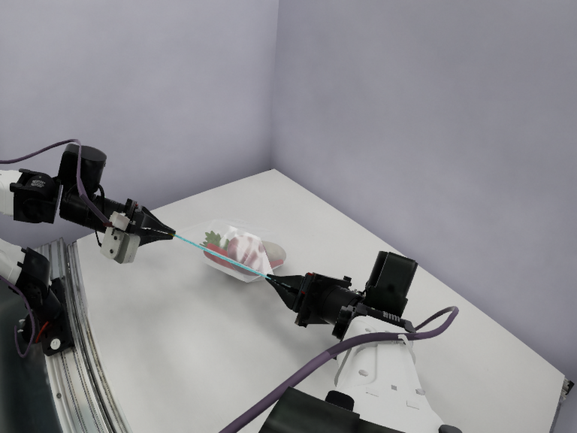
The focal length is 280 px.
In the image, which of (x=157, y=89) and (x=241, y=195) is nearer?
(x=157, y=89)

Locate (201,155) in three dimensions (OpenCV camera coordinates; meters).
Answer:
(-0.272, -0.189, 0.848)

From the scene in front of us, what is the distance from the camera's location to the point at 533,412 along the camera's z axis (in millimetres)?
317

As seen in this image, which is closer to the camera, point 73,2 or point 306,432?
point 306,432

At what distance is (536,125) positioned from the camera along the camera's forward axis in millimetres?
355

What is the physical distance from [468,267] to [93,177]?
76.1cm

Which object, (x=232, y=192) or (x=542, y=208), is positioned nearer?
(x=542, y=208)

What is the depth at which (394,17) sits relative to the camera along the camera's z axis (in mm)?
487

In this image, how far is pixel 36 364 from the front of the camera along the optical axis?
34.3 centimetres

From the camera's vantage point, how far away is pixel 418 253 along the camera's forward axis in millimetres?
670

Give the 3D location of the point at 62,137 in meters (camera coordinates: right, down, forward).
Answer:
(-0.564, -0.196, 0.534)

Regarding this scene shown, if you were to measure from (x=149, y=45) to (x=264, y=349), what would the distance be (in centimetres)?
74.2

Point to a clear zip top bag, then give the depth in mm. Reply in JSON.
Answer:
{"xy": [219, 236], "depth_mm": 519}

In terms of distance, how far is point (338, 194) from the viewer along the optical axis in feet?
2.725

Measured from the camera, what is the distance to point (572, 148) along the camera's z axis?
0.310 meters

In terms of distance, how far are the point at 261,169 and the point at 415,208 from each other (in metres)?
0.595

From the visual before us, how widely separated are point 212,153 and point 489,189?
0.775 meters

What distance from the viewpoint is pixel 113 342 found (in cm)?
43.2
